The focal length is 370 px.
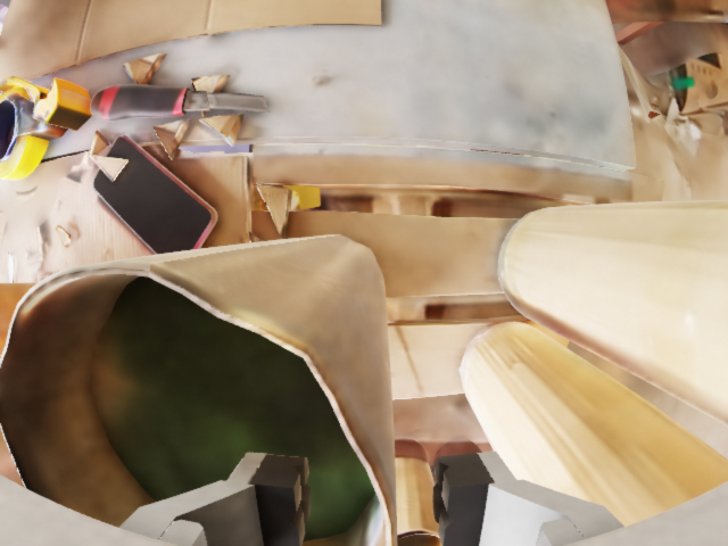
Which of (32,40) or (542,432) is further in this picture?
(32,40)

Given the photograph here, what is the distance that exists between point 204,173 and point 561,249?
352mm

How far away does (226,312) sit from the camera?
0.057 m

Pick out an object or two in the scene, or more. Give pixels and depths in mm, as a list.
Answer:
- black phone (171, 222): 347 mm
- small cardboard triangle scrap (138, 73): 330 mm

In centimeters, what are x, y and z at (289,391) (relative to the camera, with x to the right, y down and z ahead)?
(-2.2, 3.5, 10.5)

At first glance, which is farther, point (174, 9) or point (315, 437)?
point (174, 9)

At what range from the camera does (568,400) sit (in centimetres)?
21.4

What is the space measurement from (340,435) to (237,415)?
0.033 metres

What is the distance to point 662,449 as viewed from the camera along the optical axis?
133 mm

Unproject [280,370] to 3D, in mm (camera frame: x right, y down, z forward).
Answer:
(-25, 29, 104)

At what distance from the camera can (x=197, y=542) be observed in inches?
1.69

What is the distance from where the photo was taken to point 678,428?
148mm

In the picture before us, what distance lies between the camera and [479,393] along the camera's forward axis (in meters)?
0.324

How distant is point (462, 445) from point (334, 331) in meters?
0.795

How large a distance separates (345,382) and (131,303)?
85 mm

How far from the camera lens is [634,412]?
6.84 inches

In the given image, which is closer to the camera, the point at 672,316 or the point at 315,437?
the point at 315,437

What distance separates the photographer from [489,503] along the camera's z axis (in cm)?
6.2
